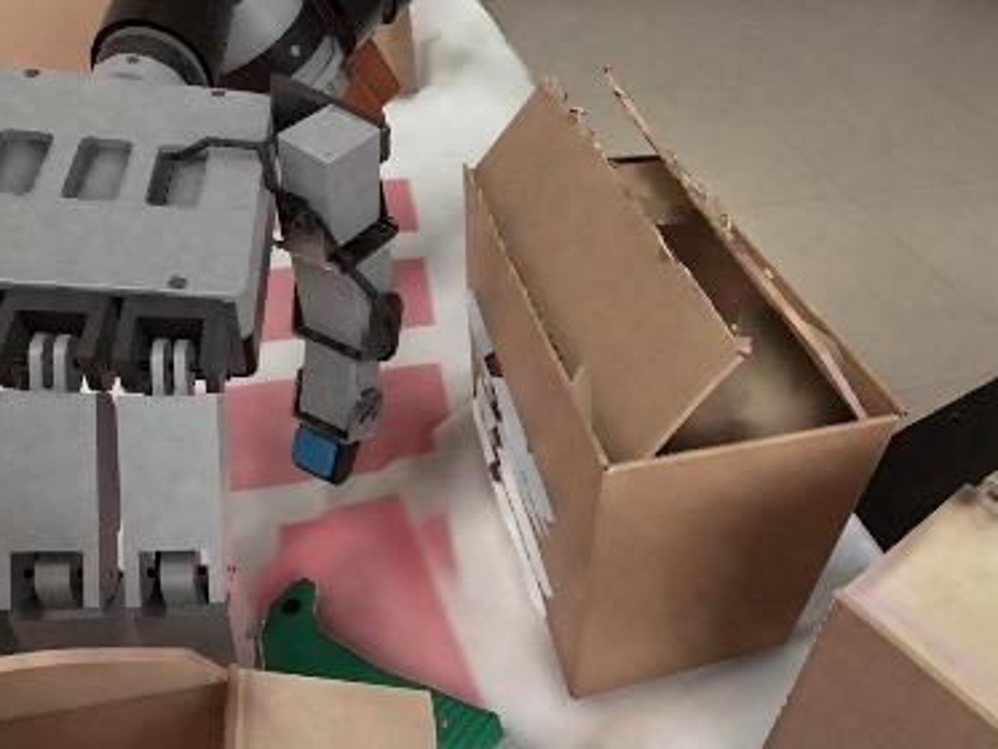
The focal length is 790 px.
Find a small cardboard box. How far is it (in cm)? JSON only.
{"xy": [723, 485], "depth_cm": 26.2}
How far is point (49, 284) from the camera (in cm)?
22.7
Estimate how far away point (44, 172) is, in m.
0.253
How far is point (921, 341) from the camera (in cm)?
135.0
